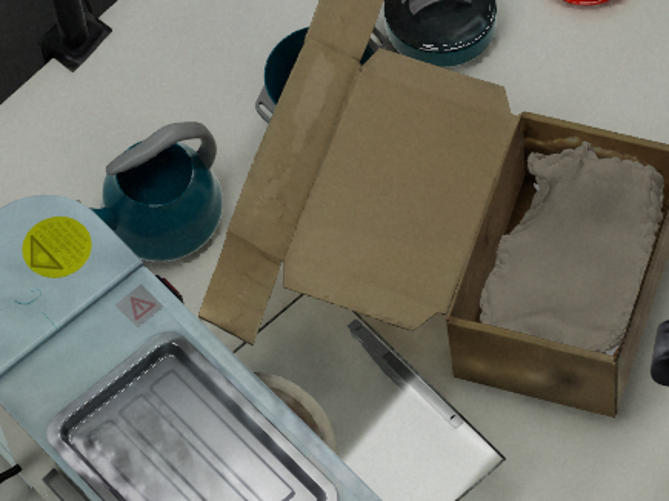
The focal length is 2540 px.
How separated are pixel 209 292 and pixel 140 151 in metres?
0.201

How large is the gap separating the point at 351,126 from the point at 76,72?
13.60 inches

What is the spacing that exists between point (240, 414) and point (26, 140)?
512mm

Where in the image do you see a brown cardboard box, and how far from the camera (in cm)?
[436, 202], 234.7 cm

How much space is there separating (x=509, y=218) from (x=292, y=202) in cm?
24.4

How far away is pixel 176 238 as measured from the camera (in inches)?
95.70

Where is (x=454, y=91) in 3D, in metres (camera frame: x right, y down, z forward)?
(0.113, -0.150, 2.402)

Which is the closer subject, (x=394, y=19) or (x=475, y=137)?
(x=475, y=137)

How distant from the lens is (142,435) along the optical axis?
7.065ft

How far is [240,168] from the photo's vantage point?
2.509m

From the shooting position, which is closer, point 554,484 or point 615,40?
point 554,484

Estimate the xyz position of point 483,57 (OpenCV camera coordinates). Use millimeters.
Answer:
(150, -194, 2557)

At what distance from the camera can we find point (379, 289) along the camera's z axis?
2303 millimetres

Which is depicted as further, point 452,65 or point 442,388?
point 452,65

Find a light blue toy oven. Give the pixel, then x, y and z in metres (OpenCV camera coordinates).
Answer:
(69, 280), at (-0.231, 0.026, 2.218)

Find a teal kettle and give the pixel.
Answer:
[157,208]

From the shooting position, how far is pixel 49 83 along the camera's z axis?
256.9 cm

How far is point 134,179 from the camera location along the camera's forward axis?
2.506 meters

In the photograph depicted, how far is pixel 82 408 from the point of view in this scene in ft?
7.082

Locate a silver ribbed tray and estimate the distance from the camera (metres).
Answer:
(179, 412), 2.162 metres

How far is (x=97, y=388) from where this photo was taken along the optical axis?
2.167 metres
